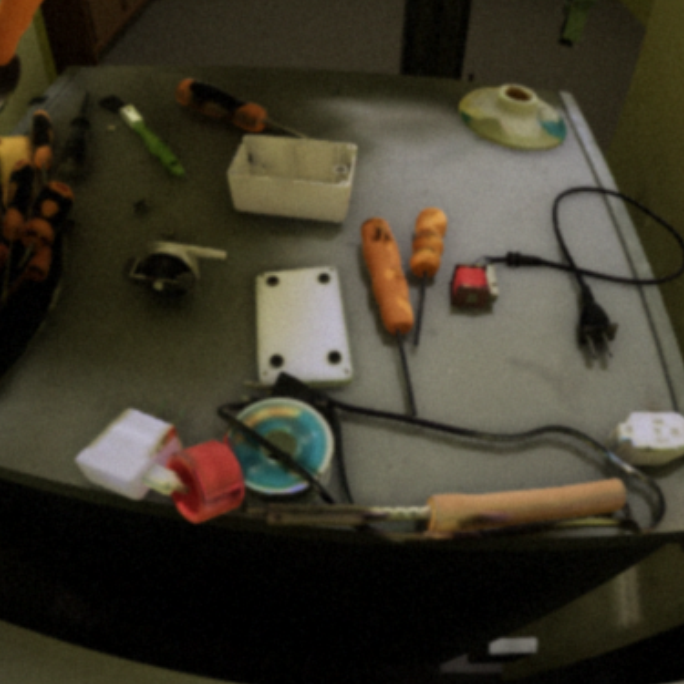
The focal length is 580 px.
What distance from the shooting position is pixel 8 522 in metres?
0.465

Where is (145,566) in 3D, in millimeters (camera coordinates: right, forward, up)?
(-173, 491, -211)

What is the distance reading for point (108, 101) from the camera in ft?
1.774

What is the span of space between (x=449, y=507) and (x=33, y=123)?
1.650 ft

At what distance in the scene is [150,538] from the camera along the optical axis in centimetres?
40.6

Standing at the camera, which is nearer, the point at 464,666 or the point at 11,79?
the point at 11,79

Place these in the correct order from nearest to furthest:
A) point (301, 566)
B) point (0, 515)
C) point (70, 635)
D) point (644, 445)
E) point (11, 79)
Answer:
1. point (11, 79)
2. point (644, 445)
3. point (301, 566)
4. point (0, 515)
5. point (70, 635)

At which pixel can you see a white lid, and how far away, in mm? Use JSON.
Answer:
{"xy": [285, 307], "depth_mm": 383}

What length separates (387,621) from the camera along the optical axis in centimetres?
57.7

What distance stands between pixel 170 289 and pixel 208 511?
16.0 centimetres

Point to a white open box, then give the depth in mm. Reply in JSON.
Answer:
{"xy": [274, 185], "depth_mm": 412}

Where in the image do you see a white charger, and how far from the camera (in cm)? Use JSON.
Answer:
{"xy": [104, 460], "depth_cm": 27.4}

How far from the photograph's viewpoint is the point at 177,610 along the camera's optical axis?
0.685 m

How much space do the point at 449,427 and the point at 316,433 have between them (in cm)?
8.0

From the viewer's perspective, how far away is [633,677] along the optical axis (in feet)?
3.075

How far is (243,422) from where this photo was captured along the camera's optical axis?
305mm

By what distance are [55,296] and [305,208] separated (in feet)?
0.643

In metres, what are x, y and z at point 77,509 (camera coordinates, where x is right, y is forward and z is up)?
(-0.184, 0.378, -0.126)

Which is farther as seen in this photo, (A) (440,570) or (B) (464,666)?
(B) (464,666)

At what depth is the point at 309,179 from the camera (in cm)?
46.6
